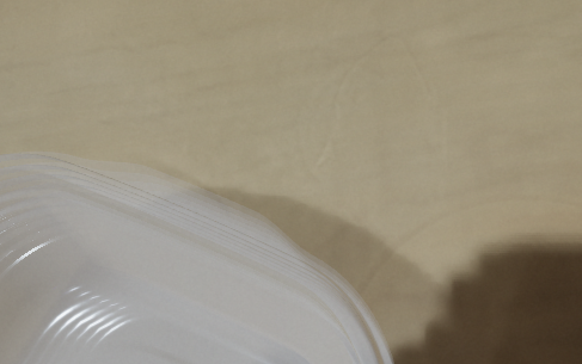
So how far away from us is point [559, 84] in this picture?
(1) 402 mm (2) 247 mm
2
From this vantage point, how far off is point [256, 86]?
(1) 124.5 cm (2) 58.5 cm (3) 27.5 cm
3
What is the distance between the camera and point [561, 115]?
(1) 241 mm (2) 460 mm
1
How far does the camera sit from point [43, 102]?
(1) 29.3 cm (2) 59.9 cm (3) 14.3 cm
1
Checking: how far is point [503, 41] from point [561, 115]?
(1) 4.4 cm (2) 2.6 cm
1
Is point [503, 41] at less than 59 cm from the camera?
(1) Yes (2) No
1
